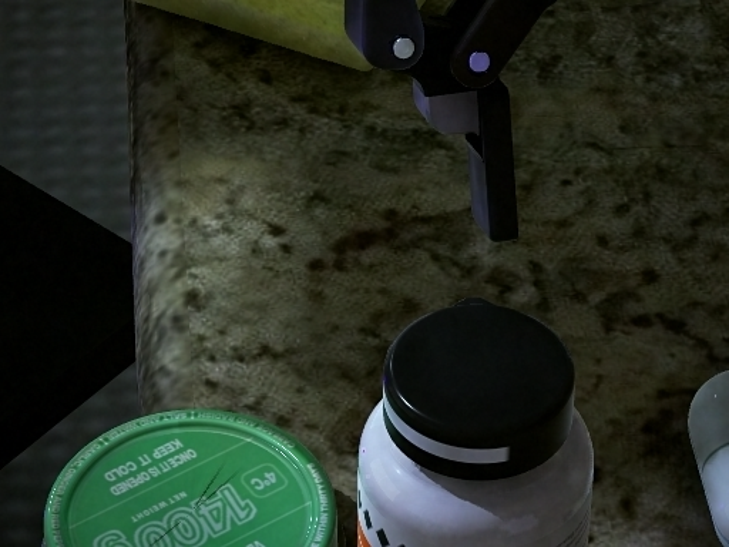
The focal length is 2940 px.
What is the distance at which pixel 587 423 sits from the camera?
0.748 m

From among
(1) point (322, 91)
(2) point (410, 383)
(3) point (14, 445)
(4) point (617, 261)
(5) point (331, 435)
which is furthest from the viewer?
(3) point (14, 445)

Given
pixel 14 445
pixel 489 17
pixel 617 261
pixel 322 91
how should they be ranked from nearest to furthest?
pixel 489 17
pixel 617 261
pixel 322 91
pixel 14 445

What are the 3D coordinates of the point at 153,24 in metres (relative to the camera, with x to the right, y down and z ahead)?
(-0.063, -0.074, 0.872)

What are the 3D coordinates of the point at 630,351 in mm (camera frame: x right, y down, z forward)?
(69, 20, 768)

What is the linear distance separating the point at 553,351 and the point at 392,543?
0.054 meters

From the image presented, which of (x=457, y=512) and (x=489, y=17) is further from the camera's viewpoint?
(x=489, y=17)

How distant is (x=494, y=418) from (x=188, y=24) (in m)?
0.299

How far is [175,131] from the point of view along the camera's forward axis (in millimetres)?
834

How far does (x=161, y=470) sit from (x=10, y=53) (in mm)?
1732

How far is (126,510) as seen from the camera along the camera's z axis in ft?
2.314

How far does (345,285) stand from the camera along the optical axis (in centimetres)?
78.6

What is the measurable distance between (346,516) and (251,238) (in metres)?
0.106

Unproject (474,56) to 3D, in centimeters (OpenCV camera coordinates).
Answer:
(2.5, -4.9, 66.9)

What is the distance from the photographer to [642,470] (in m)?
0.736

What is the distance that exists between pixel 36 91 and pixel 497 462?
1.807m

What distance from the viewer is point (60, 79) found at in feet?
7.839

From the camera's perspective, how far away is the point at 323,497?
2.316 ft

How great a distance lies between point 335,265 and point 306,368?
0.040 metres

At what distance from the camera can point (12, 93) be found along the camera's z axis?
2376 millimetres

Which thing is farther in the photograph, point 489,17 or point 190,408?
point 190,408

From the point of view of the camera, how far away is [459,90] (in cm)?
67.7
